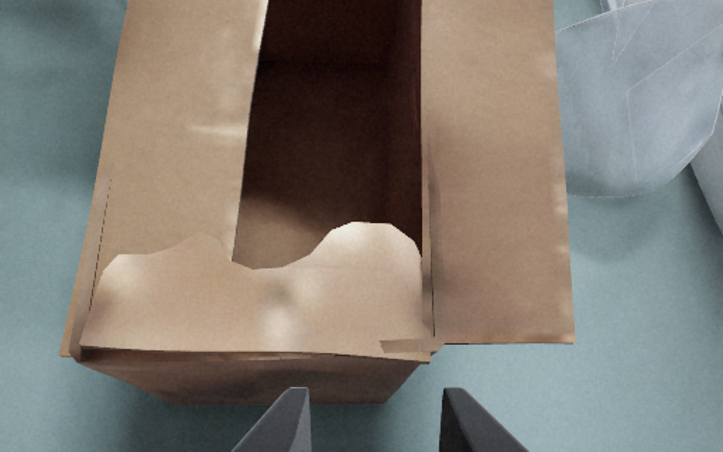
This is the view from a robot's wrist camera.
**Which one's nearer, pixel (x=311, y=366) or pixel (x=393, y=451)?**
pixel (x=311, y=366)

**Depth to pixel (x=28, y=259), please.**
34.7cm

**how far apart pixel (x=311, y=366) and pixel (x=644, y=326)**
21.6cm

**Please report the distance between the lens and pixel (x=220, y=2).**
24.1cm

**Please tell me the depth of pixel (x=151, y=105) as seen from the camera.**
22.1cm

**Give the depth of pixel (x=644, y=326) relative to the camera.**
34.8cm

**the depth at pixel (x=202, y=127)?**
22.1cm

